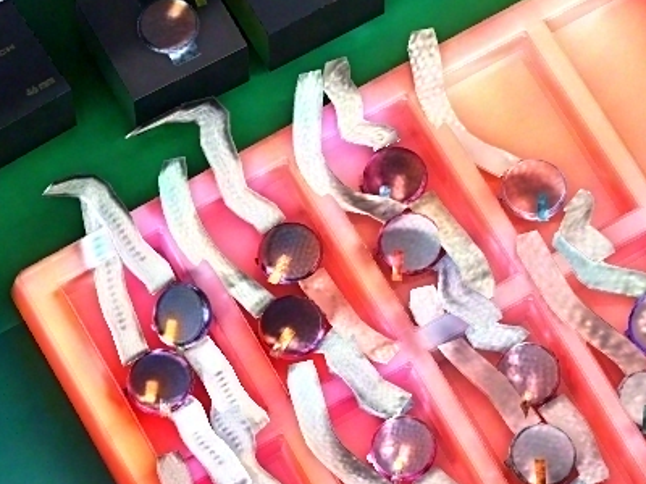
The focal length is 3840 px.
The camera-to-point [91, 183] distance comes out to 2.7m.
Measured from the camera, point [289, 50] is 2.7m away.
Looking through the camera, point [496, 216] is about 2.7m away.
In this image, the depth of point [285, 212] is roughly 2.7m.
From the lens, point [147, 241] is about 2.7m away.
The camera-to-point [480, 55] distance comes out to 2.7m.
